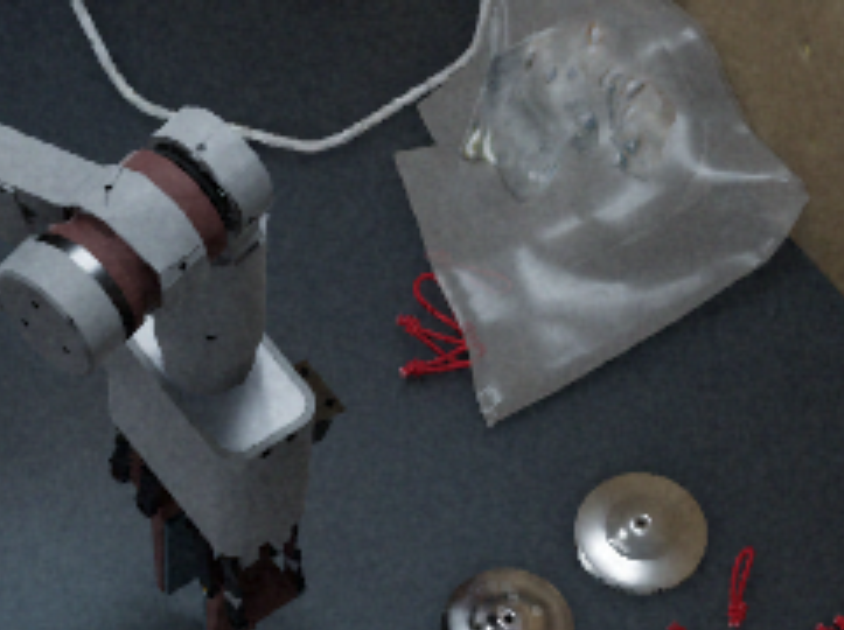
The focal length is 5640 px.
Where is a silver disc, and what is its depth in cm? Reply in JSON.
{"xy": [632, 565], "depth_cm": 226.2}
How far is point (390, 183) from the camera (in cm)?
235.2
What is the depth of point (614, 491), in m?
2.278
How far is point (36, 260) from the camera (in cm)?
189.3
